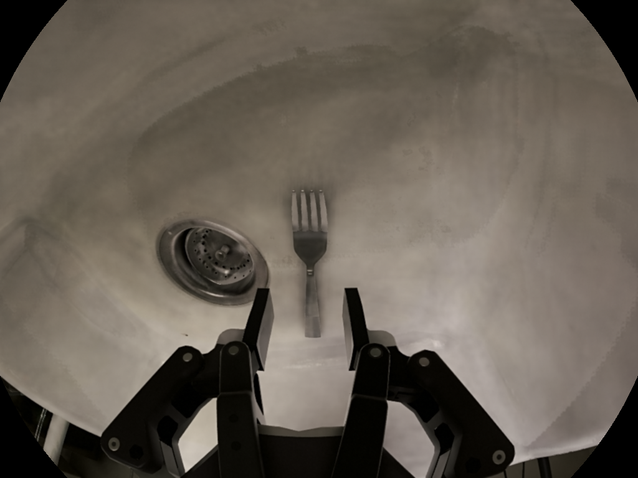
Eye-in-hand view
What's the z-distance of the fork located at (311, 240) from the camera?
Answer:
about 18.2 cm
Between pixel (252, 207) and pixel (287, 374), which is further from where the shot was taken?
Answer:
pixel (287, 374)
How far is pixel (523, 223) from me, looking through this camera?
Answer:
about 11.8 cm
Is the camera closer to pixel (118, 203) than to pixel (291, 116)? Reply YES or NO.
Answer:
NO
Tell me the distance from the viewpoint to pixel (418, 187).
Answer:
about 15.4 cm
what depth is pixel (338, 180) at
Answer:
about 15.3 cm
